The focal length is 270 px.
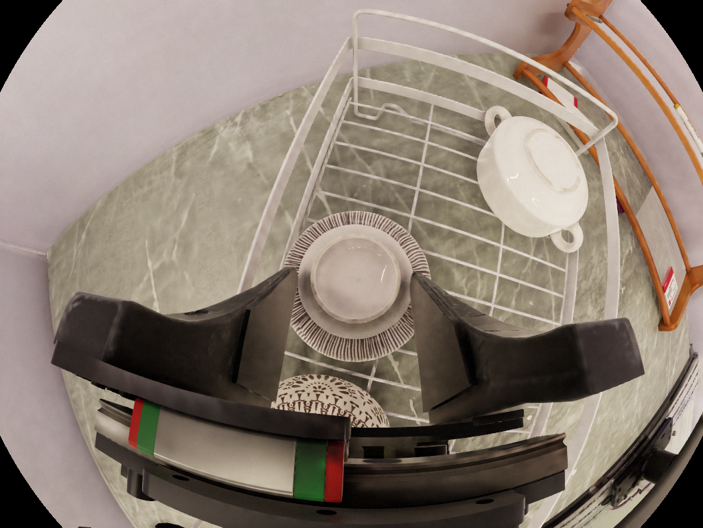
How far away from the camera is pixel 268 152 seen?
279 mm

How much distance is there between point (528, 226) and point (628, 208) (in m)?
0.260

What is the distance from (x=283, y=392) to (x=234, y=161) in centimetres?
25.2

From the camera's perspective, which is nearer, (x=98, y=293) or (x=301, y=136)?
(x=301, y=136)

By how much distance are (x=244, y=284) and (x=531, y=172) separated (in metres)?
0.215

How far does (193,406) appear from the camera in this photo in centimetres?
2.6

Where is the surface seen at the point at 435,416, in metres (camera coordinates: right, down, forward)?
(0.036, 0.066, 0.100)

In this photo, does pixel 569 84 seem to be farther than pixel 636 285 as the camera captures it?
No

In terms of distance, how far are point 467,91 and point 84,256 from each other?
606 millimetres

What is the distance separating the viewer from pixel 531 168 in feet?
0.546

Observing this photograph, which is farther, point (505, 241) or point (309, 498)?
point (505, 241)

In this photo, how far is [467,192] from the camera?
0.876ft

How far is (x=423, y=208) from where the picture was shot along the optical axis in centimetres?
26.4

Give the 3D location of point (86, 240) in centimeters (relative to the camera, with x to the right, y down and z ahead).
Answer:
(-40.6, -3.5, 26.9)

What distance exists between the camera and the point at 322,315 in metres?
0.152

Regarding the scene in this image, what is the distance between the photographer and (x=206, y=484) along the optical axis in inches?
0.96

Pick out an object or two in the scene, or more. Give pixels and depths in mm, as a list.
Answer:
- orange brown wooden shelf [655, 229]: 236 mm
- white wire dish rack [390, 88]: 232 mm
- white round container [523, 162]: 168 mm

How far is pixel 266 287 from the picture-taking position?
0.109 m
